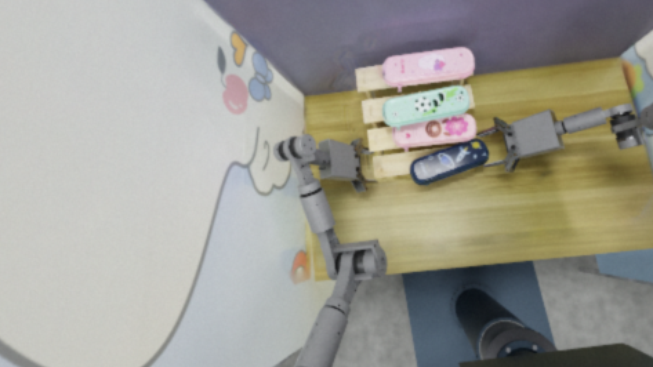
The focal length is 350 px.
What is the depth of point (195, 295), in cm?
61.3
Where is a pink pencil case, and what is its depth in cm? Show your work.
Pixel: (418, 72)
Opposite edges: (382, 77), (473, 57)
Size in pixels = sqrt((473 - 382)^2 + (77 - 57)^2) = 93 px
Real size ≈ 21.8 cm
Depth = focal length * real size / size in pixels = 350 * 21.8 / 93 = 82.0 cm
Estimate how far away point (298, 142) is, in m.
0.710
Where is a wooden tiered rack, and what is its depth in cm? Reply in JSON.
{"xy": [369, 80], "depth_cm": 88.8}
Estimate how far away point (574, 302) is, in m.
1.552
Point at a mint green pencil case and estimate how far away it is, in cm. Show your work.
Pixel: (449, 97)
Opposite edges: (384, 117), (469, 95)
Size in pixels = sqrt((469 - 384)^2 + (117 - 95)^2) = 88 px
Real size ≈ 21.7 cm
Depth = focal length * real size / size in pixels = 350 * 21.7 / 88 = 86.3 cm
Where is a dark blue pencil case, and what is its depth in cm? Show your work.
Pixel: (476, 148)
Opposite edges: (411, 176), (487, 147)
Size in pixels = sqrt((487 - 411)^2 + (176 - 147)^2) = 81 px
Real size ≈ 21.8 cm
Depth = focal length * real size / size in pixels = 350 * 21.8 / 81 = 94.2 cm
